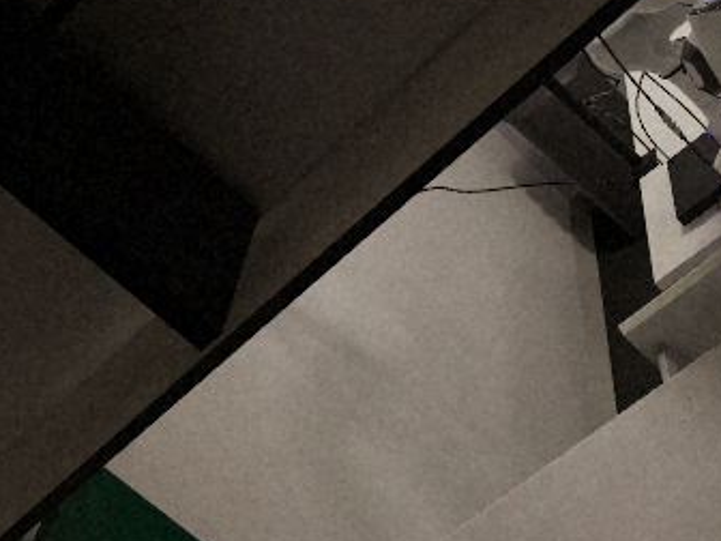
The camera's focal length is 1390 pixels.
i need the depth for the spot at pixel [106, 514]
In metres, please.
1.94m.

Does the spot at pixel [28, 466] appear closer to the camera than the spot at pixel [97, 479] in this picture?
Yes.

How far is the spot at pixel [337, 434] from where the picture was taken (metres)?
2.73m.

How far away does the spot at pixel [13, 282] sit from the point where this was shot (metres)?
1.73m.

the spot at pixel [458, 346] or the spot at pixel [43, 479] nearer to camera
The spot at pixel [43, 479].

